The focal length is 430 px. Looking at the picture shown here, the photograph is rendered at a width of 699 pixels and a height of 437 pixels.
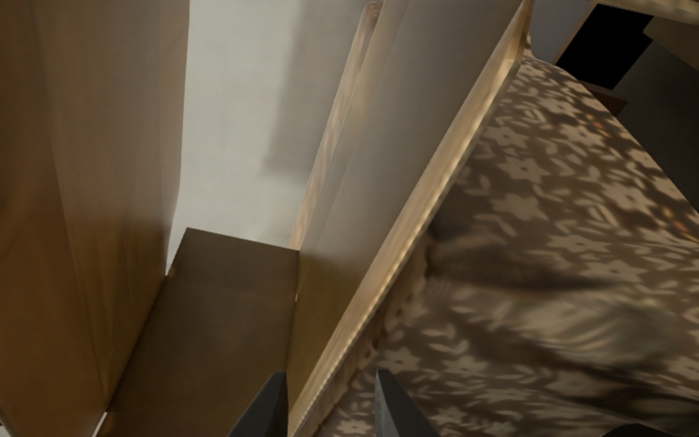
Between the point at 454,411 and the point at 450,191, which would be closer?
the point at 450,191

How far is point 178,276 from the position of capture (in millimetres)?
643

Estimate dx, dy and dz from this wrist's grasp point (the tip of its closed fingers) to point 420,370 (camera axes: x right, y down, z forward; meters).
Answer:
(0.058, 0.073, 0.220)

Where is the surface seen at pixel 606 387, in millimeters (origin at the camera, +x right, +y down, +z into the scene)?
(175, 115, 291)

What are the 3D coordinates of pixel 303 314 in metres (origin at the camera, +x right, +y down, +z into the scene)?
(-0.059, 0.123, 0.550)

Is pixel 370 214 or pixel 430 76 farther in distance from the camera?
pixel 370 214

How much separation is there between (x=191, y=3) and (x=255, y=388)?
1.778 ft

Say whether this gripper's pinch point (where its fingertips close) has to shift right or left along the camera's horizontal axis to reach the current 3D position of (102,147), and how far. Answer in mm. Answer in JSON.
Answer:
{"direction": "left", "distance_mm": 176}

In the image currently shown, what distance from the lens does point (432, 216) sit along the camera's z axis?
0.456 feet

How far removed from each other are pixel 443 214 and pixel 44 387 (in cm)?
30.9

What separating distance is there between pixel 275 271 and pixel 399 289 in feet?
1.415

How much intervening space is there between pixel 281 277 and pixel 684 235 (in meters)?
0.521

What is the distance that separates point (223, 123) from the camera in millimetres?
760

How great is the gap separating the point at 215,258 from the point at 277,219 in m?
0.276

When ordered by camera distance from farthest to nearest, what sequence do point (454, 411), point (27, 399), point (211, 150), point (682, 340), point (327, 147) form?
point (211, 150)
point (327, 147)
point (454, 411)
point (27, 399)
point (682, 340)

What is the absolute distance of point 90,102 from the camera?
0.898 feet

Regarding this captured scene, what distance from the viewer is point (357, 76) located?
566mm

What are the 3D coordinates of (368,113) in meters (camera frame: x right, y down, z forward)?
(0.019, -0.106, 0.433)

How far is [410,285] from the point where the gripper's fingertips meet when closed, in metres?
0.172

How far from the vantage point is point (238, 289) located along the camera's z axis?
0.655 meters

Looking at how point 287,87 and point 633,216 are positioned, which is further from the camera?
point 287,87

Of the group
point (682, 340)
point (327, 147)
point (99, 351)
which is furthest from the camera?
point (327, 147)

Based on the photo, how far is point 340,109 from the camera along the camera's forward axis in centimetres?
63.9

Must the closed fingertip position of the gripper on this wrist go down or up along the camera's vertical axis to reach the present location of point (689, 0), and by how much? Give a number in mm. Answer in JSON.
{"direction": "up", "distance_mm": 88}

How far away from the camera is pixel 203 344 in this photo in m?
0.578

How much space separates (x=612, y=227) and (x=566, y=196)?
0.120ft

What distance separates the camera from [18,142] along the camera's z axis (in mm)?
205
